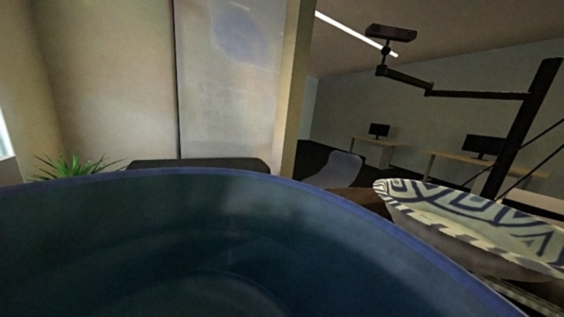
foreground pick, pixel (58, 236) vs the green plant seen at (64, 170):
pixel (58, 236)
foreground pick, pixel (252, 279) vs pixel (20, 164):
pixel (252, 279)
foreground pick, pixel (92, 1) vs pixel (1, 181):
pixel (1, 181)
